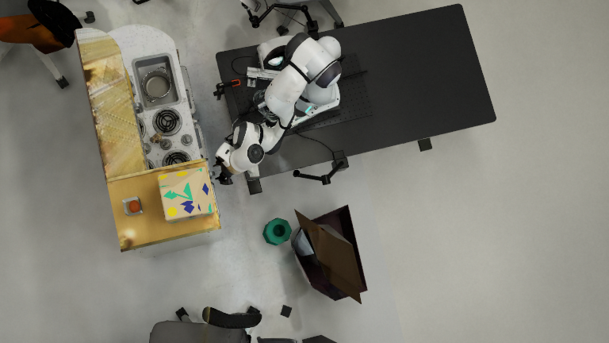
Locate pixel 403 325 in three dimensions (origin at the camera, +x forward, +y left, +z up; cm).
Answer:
(358.6, -54.3, -84.3)

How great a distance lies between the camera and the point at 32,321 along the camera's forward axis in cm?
330.8

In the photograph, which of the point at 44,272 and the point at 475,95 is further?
the point at 44,272

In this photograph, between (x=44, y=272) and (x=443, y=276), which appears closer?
(x=44, y=272)

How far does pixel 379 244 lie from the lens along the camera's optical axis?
3638 mm

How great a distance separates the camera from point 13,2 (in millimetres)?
3086

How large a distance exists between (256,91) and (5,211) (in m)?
1.511

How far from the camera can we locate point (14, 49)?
11.508ft

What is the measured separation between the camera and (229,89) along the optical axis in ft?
9.593

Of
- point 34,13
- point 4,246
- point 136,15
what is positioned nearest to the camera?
point 34,13

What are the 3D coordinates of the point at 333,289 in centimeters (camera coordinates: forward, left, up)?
(337.2, -15.0, -60.8)

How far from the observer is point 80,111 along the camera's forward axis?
350.8cm

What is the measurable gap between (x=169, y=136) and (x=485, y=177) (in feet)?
6.127

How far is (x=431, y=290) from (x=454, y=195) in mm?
559

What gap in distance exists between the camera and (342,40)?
3040 millimetres

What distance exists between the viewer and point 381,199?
12.072 ft

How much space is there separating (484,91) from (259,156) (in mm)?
1301
